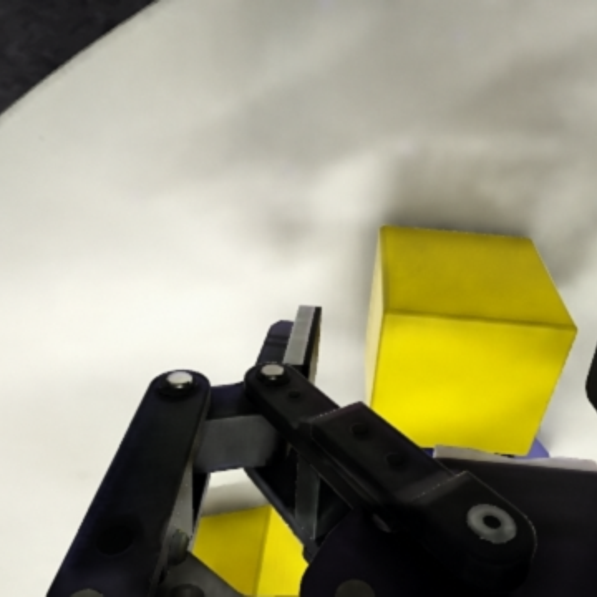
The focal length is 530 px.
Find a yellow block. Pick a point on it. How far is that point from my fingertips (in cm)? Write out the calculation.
Where the fingertips would meet: pixel (450, 328), depth ≈ 17.3 cm
Yellow block: pixel (430, 354), depth ≈ 14.0 cm
Forward = object depth - fingertip depth = 14.0 - 17.3 = -3.3 cm
Right of the fingertips ≈ -1.1 cm
Down from the fingertips ≈ 0.5 cm
Total distance = sqrt(forward^2 + right^2 + down^2) = sqrt((-3.3)^2 + (-1.1)^2 + 0.5^2) = 3.5 cm
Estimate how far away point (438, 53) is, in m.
0.143
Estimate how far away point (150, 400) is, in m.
0.103
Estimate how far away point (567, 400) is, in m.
0.215
